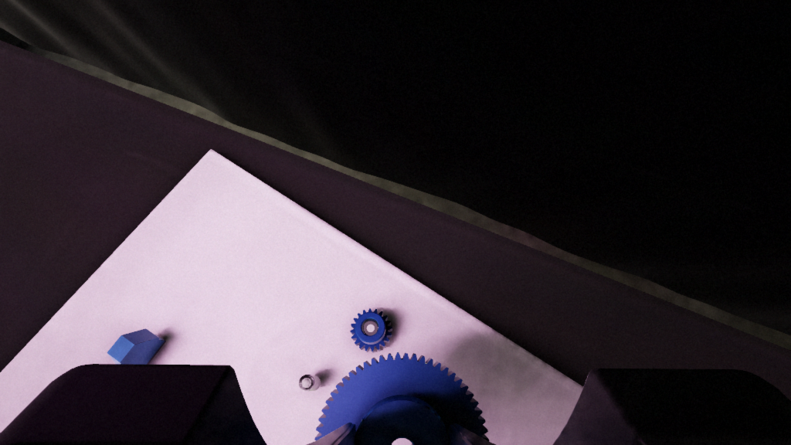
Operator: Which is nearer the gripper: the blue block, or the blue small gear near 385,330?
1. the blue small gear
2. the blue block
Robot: 1
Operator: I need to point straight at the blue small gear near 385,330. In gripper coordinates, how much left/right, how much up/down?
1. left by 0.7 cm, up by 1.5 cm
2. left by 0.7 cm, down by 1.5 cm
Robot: 2
